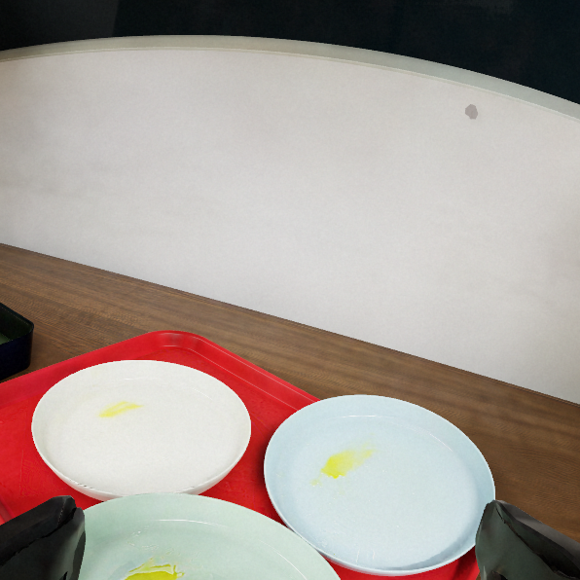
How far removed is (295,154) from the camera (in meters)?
0.586

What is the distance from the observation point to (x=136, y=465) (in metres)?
0.325

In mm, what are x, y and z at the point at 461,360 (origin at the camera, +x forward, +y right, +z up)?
(594, 233, -92)

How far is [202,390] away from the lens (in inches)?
16.99

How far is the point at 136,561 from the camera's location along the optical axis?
0.235 m

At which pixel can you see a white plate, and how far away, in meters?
(126, 411), 0.387 meters

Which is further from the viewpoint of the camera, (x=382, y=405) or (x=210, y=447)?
(x=382, y=405)

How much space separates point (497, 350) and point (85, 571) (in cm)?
54.4

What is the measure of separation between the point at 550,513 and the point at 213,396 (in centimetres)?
33.8

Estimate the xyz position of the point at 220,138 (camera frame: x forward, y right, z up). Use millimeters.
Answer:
(610, -95, 209)

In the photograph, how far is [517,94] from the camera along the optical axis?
50.4 cm

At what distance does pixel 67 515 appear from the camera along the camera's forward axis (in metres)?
0.084

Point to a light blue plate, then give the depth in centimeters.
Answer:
(385, 514), 31.1 centimeters

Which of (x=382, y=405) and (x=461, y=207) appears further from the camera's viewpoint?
(x=461, y=207)

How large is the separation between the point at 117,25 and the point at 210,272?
0.446 metres

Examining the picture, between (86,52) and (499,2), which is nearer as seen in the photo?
(499,2)

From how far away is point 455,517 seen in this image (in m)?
0.309

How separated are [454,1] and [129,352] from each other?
23.22 inches

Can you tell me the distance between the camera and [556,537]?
0.063 m
